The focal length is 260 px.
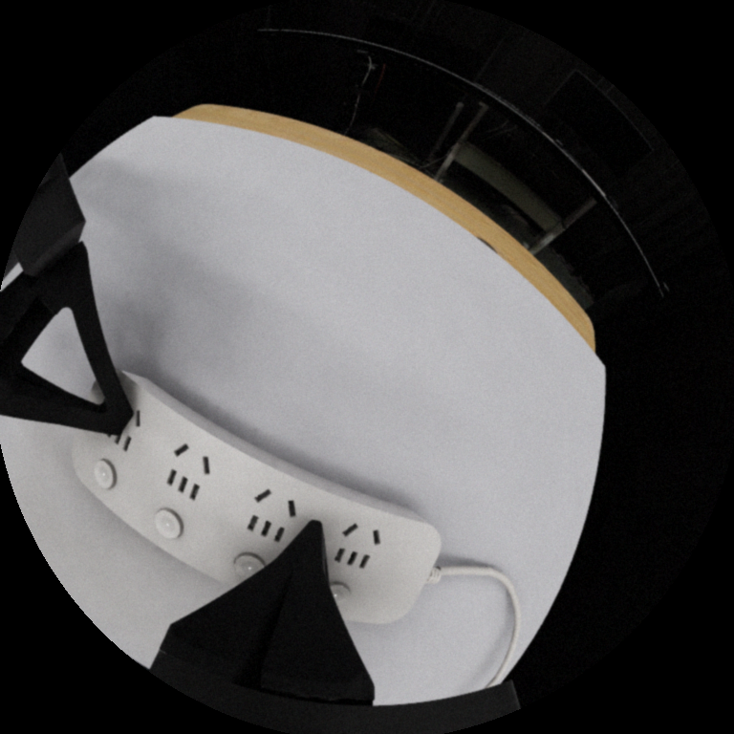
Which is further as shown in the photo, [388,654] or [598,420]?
[598,420]

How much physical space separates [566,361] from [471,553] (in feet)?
0.713

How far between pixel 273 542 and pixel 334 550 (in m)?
0.027

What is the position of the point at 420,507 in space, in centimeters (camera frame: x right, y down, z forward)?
(3.3, 8.8, 14.3)

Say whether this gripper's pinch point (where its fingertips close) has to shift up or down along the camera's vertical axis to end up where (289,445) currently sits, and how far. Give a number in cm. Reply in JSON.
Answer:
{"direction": "up", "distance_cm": 2.7}

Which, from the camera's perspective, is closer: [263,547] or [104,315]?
[263,547]

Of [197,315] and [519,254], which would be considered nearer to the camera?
[197,315]

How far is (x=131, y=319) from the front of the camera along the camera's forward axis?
0.386ft

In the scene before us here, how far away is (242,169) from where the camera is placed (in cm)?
17.1

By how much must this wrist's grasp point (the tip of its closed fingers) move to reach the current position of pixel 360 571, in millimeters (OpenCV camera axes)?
(18, 27, 1)

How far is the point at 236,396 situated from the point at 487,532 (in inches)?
7.70

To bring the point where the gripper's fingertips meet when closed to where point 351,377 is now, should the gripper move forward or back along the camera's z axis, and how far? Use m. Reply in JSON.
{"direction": "forward", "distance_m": 0.057}

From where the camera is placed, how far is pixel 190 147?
0.163 metres

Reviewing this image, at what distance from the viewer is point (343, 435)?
0.466 ft

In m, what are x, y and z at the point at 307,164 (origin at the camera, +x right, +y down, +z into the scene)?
(-0.058, -0.196, 0.192)

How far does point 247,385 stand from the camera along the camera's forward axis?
0.437 feet

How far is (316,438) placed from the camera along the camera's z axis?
13.7 cm

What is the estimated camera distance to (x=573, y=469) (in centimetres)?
19.3

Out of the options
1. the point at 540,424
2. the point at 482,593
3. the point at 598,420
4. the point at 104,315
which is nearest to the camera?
the point at 104,315

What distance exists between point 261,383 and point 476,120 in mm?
1572

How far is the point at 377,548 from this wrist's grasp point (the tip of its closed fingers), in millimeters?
31

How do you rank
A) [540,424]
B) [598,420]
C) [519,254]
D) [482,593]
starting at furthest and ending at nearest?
[519,254], [598,420], [540,424], [482,593]

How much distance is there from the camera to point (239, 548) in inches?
3.33

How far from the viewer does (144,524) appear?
7.2 cm

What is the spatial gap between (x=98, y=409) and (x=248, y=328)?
96 millimetres

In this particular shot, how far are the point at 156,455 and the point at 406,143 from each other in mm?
1907

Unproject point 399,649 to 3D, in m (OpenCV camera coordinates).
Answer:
(0.024, 0.208, 0.106)
